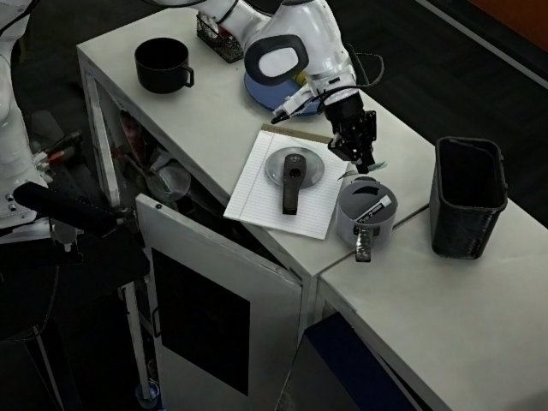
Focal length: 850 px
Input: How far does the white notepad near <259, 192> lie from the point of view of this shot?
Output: about 1.81 m
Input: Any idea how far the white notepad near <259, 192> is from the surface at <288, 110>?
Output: about 0.28 m
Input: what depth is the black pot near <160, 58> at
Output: about 2.07 m
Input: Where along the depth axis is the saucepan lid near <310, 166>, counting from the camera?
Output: about 1.84 m
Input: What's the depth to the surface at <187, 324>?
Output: about 2.12 m
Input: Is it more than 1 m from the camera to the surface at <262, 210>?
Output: yes
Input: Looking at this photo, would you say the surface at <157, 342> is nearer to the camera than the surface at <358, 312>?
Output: no
